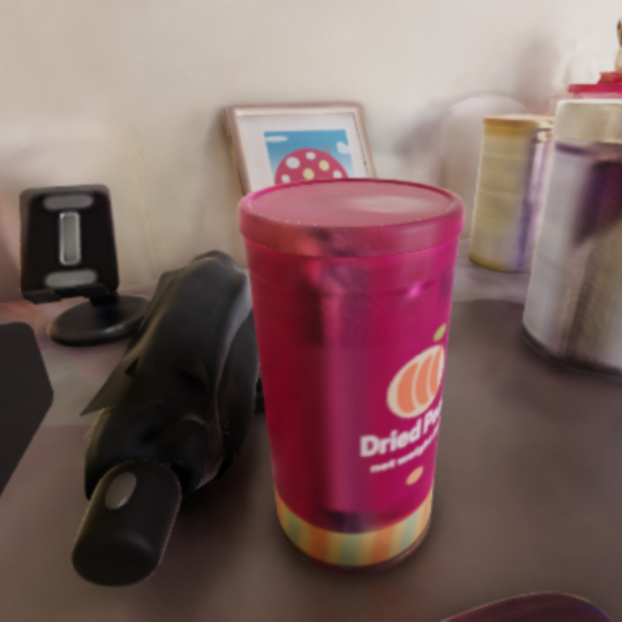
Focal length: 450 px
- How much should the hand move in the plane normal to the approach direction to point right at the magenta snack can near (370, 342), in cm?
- To line the gripper up with the magenta snack can near (370, 342) in its own frame, it should move 0.4 cm right and 3.2 cm down.
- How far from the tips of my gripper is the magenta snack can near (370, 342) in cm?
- The magenta snack can near (370, 342) is located 7.5 cm from the end effector's fingertips.
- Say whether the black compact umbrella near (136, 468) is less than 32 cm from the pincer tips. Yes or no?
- Yes
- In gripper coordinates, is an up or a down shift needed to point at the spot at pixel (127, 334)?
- In the tool frame, the vertical direction toward the spot at pixel (127, 334) is down.
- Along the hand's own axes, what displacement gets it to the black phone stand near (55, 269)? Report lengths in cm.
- The hand-frame displacement from the fingertips to the black phone stand near (55, 269) is 23.8 cm left, 7.6 cm down and 27.4 cm forward.
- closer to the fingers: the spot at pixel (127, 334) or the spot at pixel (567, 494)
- The jaws are nearer to one of the spot at pixel (127, 334) and the spot at pixel (567, 494), namely the spot at pixel (567, 494).
